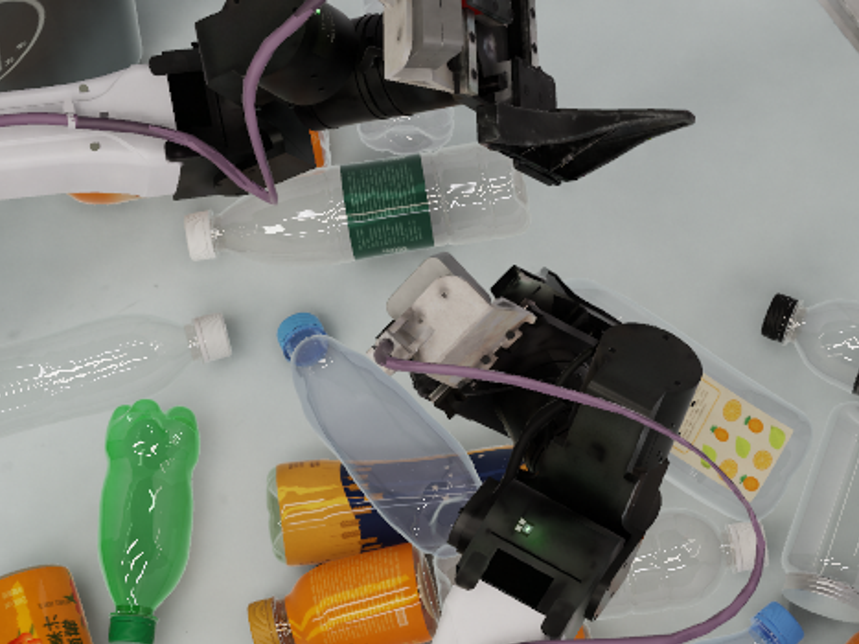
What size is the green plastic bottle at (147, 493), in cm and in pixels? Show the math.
True span: about 14.3 cm
Edge pixels: (136, 621), (156, 403)
Apparent span = sqrt((156 - 136)^2 + (621 - 403)^2) = 219 px
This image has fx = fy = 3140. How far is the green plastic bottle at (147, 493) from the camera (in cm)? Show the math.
Depth = focal length * true span / apparent span = 3140 * 14.3 / 219 = 205.0 cm
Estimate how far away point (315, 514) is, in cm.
200.7
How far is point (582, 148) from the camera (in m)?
1.675
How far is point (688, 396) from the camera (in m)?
1.636
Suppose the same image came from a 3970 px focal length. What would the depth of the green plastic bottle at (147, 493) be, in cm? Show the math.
Depth = focal length * true span / apparent span = 3970 * 14.3 / 219 = 259.2 cm
